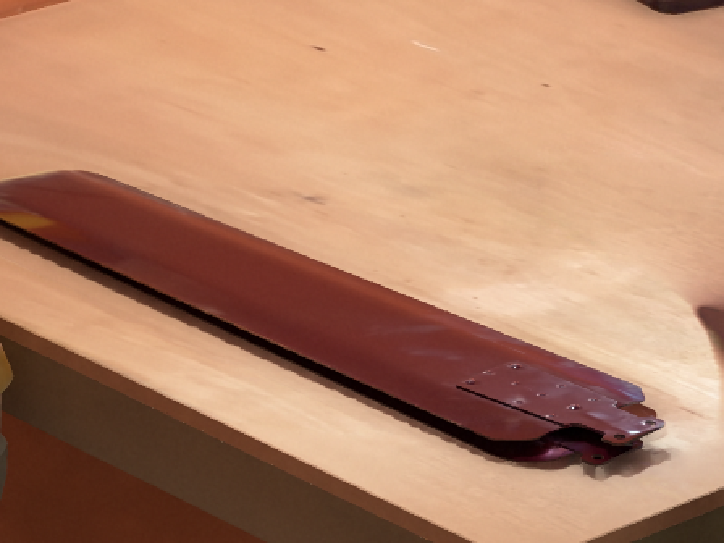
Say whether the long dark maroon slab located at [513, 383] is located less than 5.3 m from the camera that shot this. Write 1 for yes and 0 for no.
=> 1
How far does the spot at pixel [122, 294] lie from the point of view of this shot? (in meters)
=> 2.91
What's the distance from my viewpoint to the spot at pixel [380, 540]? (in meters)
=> 2.69
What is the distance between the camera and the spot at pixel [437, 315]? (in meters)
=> 2.87
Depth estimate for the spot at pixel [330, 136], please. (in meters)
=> 3.17
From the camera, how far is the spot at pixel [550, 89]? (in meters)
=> 3.26
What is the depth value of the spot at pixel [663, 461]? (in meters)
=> 2.73
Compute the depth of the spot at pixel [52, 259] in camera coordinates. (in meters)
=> 2.96
